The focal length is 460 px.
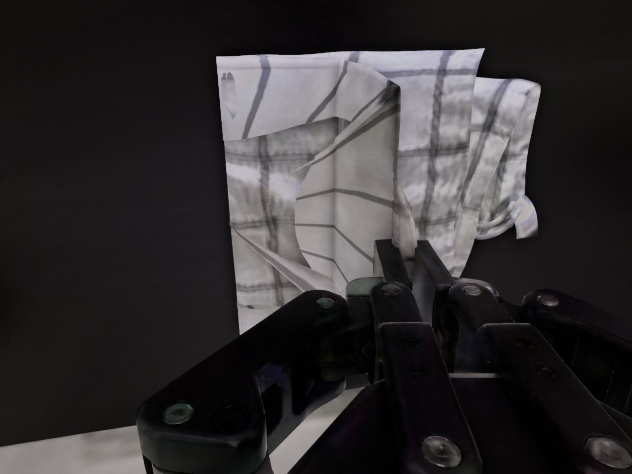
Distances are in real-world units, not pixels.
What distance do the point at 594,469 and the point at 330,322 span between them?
60 mm

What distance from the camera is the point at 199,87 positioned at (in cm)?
19.9

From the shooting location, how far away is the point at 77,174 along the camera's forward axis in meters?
0.215

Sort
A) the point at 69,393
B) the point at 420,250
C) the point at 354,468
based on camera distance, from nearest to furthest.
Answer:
the point at 354,468 → the point at 420,250 → the point at 69,393

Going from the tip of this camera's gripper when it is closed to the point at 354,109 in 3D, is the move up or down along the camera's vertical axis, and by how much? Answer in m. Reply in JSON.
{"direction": "up", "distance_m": 0.058}

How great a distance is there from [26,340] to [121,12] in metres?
0.187

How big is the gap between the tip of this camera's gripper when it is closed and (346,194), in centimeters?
4.5

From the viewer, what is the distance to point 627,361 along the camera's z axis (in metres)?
0.103

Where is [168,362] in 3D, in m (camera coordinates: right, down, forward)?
(-0.086, 0.073, 0.268)

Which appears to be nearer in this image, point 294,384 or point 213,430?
point 213,430

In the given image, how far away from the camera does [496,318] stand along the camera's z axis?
11.1 cm

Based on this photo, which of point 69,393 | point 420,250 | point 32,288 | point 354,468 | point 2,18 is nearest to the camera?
point 354,468

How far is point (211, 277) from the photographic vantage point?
0.242 m

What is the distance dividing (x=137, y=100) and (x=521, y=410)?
0.618ft

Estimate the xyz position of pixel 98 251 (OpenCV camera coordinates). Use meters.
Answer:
(-0.111, 0.007, 0.234)

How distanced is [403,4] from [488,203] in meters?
0.099

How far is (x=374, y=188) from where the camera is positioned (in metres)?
0.179

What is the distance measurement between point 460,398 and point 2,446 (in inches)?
12.87

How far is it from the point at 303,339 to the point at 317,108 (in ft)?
0.380

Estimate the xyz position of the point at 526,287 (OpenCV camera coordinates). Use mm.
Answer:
(115, 27, 249)

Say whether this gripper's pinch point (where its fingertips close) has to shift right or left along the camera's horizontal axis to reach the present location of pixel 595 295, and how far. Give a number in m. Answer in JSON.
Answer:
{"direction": "right", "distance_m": 0.123}

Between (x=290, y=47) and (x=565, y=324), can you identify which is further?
(x=290, y=47)

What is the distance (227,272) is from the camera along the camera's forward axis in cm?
24.1

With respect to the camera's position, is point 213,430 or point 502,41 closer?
point 213,430

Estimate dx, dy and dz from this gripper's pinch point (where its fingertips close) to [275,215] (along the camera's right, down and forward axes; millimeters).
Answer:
(-50, -20, 49)

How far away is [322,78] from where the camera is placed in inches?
7.41

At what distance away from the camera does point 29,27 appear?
0.187m
